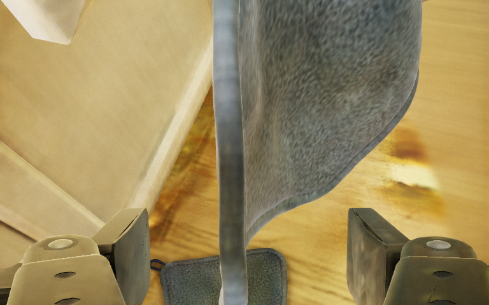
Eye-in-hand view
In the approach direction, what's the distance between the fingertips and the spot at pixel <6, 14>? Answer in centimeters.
29.4 cm
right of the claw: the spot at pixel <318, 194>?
Yes
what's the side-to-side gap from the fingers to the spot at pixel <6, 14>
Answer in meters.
Left by 0.200 m
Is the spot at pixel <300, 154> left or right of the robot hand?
Right
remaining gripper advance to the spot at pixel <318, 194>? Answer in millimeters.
150 mm
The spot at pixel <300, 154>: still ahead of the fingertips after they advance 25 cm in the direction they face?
No
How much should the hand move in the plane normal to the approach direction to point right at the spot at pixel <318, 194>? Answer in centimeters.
Right by 4.2 cm, down by 1.5 cm
